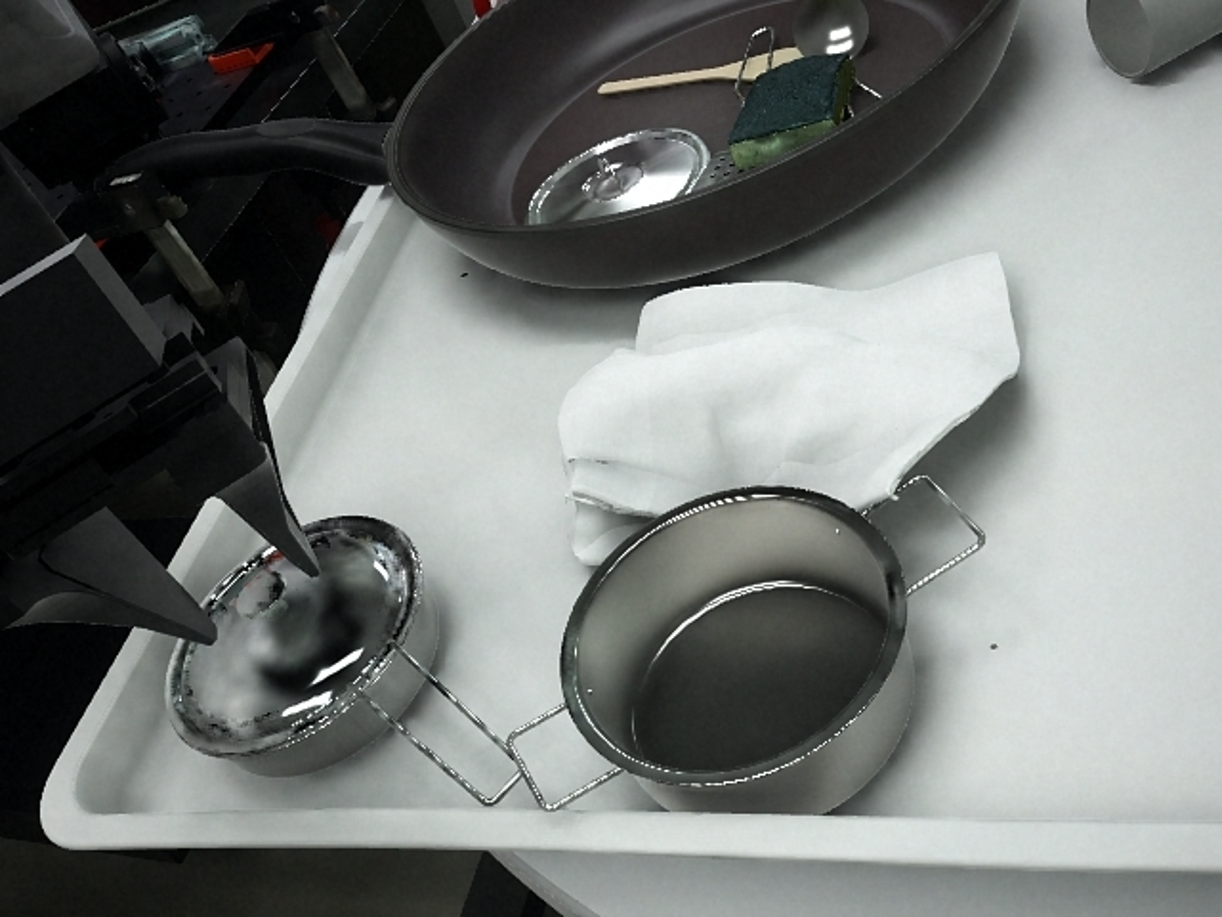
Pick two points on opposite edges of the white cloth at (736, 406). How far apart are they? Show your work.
True size ≈ 15.4 cm
Edges: (561, 443), (1019, 349)
Size in the image = √((1019 - 561)² + (443 - 349)²) = 468 px
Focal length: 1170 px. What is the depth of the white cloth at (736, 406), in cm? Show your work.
Depth = focal length × true size / size in the image = 1170 × 15.4 / 468 = 38.5 cm
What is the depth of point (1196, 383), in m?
0.36
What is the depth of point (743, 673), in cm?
35.1
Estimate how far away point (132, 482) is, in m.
0.27
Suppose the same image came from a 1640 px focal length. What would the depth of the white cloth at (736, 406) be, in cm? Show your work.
Depth = focal length × true size / size in the image = 1640 × 15.4 / 468 = 54.0 cm
